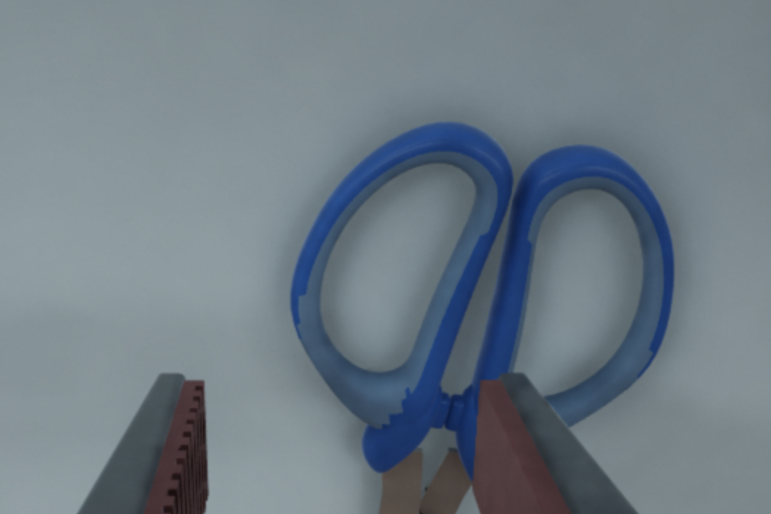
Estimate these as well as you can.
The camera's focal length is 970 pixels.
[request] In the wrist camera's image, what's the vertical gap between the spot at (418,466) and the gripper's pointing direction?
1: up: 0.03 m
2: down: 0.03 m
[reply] 2: down: 0.03 m
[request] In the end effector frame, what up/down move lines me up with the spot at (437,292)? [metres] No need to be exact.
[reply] up: 0.01 m
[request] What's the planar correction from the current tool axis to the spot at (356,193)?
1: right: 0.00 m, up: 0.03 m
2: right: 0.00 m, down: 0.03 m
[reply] 1: right: 0.00 m, up: 0.03 m
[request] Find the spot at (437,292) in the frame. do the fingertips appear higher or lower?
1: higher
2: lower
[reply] 2: lower
